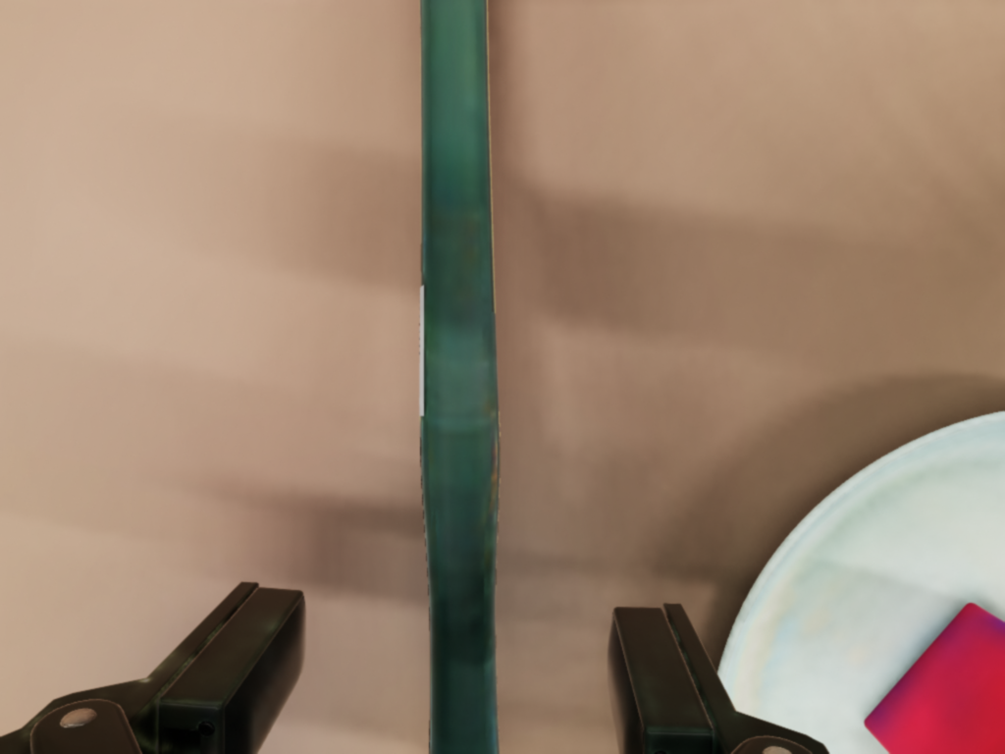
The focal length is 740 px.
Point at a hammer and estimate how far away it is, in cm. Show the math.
Location: (462, 202)
Endpoints: (420, 377), (497, 376)
Apparent size = √((497 - 420)² + (377 - 376)²) = 77 px
Physical size ≈ 1.7 cm
Distance from the camera = focal length · physical size / apparent size = 740 · 1.7 / 77 = 16.3 cm
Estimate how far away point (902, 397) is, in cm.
21.4
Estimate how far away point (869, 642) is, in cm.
22.0
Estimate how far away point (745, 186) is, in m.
0.205
